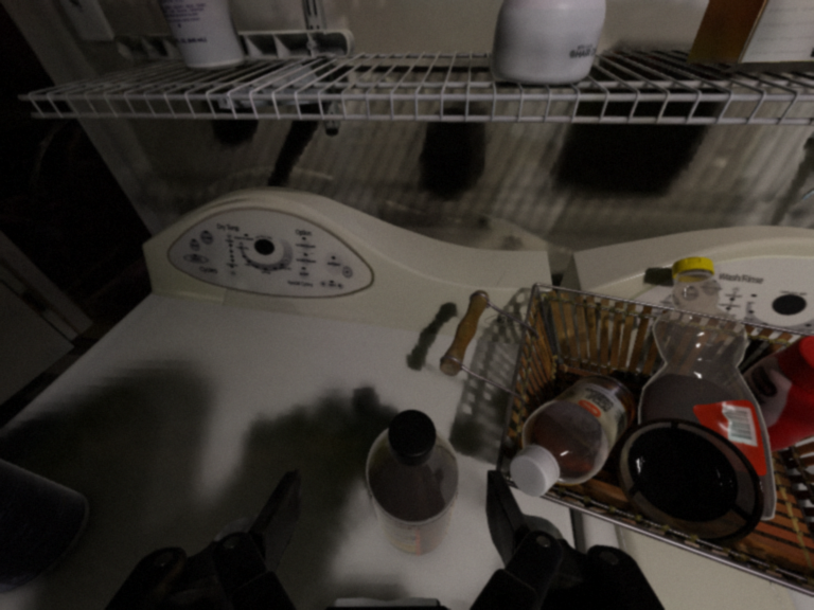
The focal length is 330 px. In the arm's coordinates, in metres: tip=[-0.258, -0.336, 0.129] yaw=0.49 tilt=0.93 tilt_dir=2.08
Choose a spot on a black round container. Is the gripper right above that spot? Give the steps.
Black round container: pixel (726, 486)
Where the gripper would land: (399, 510)
Offset right in the image ≈ 0.271 m
Offset up in the image ≈ 0.031 m
Image right, in the arm's axes = (cos(yaw), sin(yaw)) = (cos(0.49), sin(0.49)) = (0.882, 0.471)
Image up, in the arm's axes = (-sin(yaw), cos(yaw)) = (-0.471, 0.882)
Move = offset right × image right + offset up × image up = 0.271 × (0.882, 0.471) + 0.031 × (-0.471, 0.882) = (0.224, 0.155) m
Goal = tip + move = (-0.258, -0.336) + (0.224, 0.155) = (-0.034, -0.181) m
Distance to move = √(0.224² + 0.155²) = 0.272 m
Lined up (within 0.02 m)? 0.272 ≥ 0.02, so no
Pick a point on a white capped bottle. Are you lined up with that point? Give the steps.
White capped bottle: pixel (593, 398)
Where the gripper would land: (399, 510)
Offset right in the image ≈ 0.179 m
Offset up in the image ≈ 0.100 m
Image right, in the arm's axes = (cos(yaw), sin(yaw)) = (cos(0.49), sin(0.49)) = (0.882, 0.471)
Image up, in the arm's axes = (-sin(yaw), cos(yaw)) = (-0.471, 0.882)
Move = offset right × image right + offset up × image up = 0.179 × (0.882, 0.471) + 0.100 × (-0.471, 0.882) = (0.111, 0.173) m
Goal = tip + move = (-0.258, -0.336) + (0.111, 0.173) = (-0.147, -0.163) m
Distance to move = √(0.111² + 0.173²) = 0.206 m
Lined up (within 0.02 m)? 0.206 ≥ 0.02, so no
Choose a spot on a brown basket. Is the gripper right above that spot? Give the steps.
Brown basket: pixel (469, 325)
Where the gripper would land: (399, 510)
Offset right in the image ≈ 0.068 m
Offset up in the image ≈ 0.166 m
Image right, in the arm's axes = (cos(yaw), sin(yaw)) = (cos(0.49), sin(0.49)) = (0.882, 0.471)
Image up, in the arm's axes = (-sin(yaw), cos(yaw)) = (-0.471, 0.882)
Move = offset right × image right + offset up × image up = 0.068 × (0.882, 0.471) + 0.166 × (-0.471, 0.882) = (-0.018, 0.178) m
Goal = tip + move = (-0.258, -0.336) + (-0.018, 0.178) = (-0.276, -0.158) m
Distance to move = √((-0.018)² + 0.178²) = 0.179 m
Lined up (within 0.02 m)? 0.179 ≥ 0.02, so no
